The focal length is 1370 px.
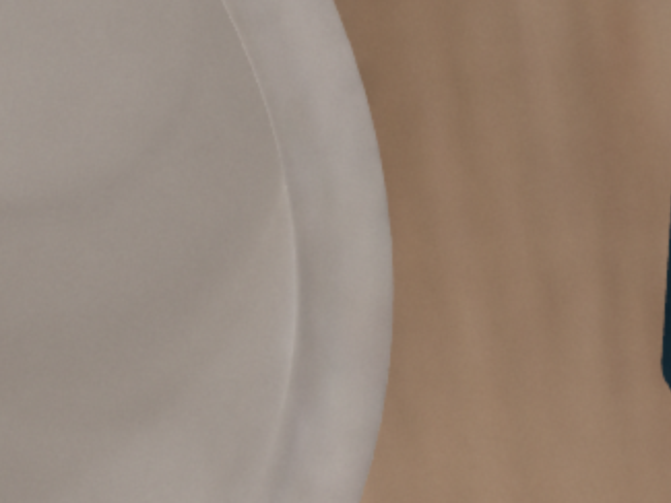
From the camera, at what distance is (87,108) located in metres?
0.177

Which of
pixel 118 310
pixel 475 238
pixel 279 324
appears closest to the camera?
pixel 279 324

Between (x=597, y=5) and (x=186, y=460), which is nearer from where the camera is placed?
(x=186, y=460)

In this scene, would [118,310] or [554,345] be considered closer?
[118,310]

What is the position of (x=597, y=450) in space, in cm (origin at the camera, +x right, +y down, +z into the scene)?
(4.0, 3.0, 20.5)

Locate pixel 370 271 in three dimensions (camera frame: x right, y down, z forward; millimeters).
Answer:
(2, 1, 83)

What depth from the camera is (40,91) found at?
0.580ft

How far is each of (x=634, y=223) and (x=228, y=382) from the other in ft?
0.281

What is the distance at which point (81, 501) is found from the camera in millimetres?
132

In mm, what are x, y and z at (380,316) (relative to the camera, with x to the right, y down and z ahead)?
(3, 4, 84)

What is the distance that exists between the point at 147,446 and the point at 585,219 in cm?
8.3

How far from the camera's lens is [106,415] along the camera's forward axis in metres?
0.147

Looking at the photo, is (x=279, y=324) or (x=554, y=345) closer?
(x=279, y=324)

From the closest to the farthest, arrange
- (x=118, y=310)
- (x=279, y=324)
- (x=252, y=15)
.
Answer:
1. (x=252, y=15)
2. (x=279, y=324)
3. (x=118, y=310)

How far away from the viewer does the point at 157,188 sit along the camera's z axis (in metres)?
0.176

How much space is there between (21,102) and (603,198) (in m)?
0.080

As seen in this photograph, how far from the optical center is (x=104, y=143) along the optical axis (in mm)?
178

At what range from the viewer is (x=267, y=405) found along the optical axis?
10.6 cm

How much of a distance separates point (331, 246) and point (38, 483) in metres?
0.068

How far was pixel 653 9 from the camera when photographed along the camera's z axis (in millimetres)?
182

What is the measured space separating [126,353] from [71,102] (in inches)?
1.43

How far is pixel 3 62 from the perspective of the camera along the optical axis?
176 millimetres

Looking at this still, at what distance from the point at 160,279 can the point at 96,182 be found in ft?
0.061
